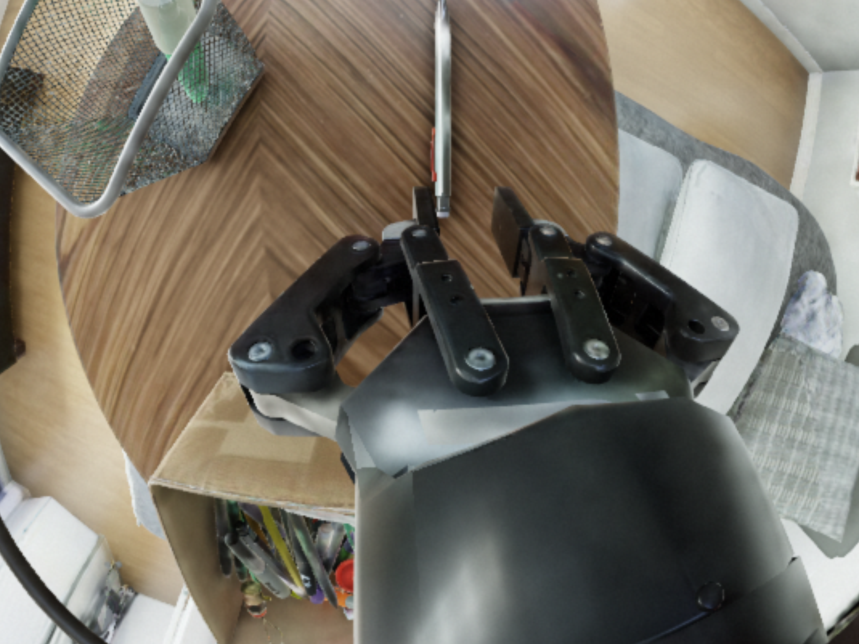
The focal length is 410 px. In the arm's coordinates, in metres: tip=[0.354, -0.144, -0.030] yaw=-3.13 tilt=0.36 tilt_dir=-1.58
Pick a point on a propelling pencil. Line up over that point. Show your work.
Propelling pencil: at (440, 24)
Spot straight below the gripper: (445, 198)
Gap right in the picture ≈ 0.000 m
Gap up in the picture ≈ 0.098 m
Picture right, in the arm's axes = (cos(yaw), sin(yaw)) = (cos(-3.13), sin(-3.13)) = (-1.000, -0.012)
Picture up, in the arm's axes = (-sin(yaw), cos(yaw)) = (0.012, -1.000)
Move = gap right * picture right + gap up * picture up = 0.000 * (-1.000, -0.012) + 0.098 * (0.012, -1.000) = (0.001, -0.098) m
Goal = tip + move = (0.354, -0.144) + (0.001, -0.098) = (0.355, -0.242) m
Length of the move = sqrt(0.001^2 + (-0.098)^2) = 0.098 m
Lined up to begin with (within 0.02 m)? 0.098 >= 0.02, so no
